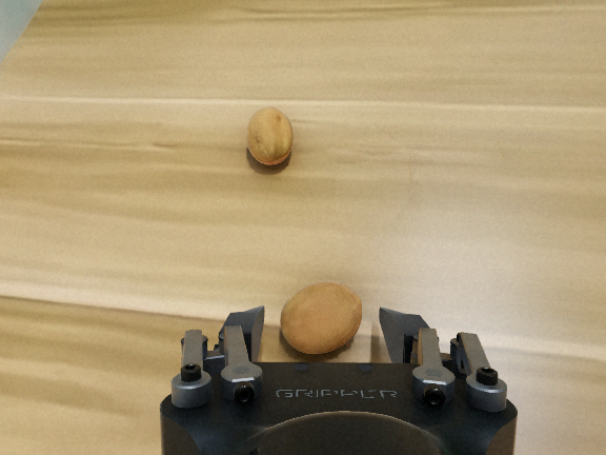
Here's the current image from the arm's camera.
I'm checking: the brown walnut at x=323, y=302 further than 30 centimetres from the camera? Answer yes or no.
no
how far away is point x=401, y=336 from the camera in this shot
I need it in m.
0.175 metres
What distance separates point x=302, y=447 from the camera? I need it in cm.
8.1 centimetres
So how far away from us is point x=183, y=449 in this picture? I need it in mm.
107 millimetres
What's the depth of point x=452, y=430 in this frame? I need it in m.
0.105 metres
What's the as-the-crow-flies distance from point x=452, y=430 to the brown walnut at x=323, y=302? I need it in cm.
11.6 centimetres
